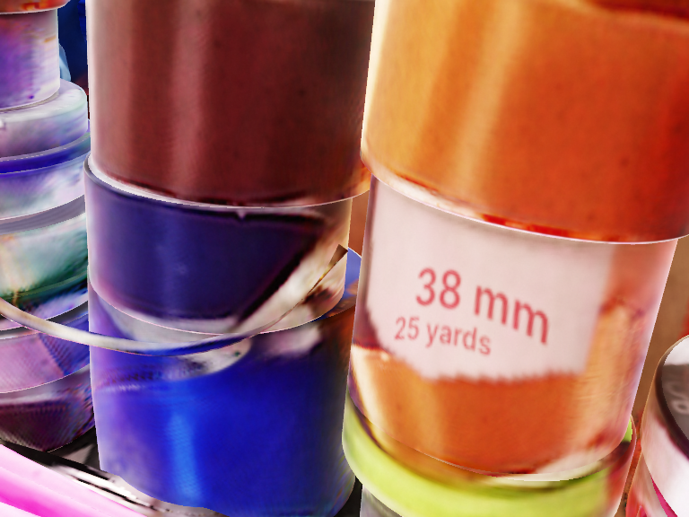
<question>Where along the depth axis is the point at column 636, row 499, counting from the camera?</question>
<answer>about 6.5 in</answer>
<question>Where along the depth axis is the point at column 196, row 336, counting from the camera?</question>
<answer>about 7.3 in</answer>
<question>Where along the depth axis is the point at column 614, row 192, counting from the camera?</question>
<answer>about 5.1 in</answer>
<question>Where along the depth axis is the point at column 318, row 168, counting from the camera?</question>
<answer>about 6.7 in</answer>
<question>Where along the depth axis is the point at column 327, row 432, counting from the camera?</question>
<answer>about 8.3 in</answer>
<question>Where along the depth axis is the point at column 353, row 22, counting from the camera?</question>
<answer>about 6.4 in</answer>
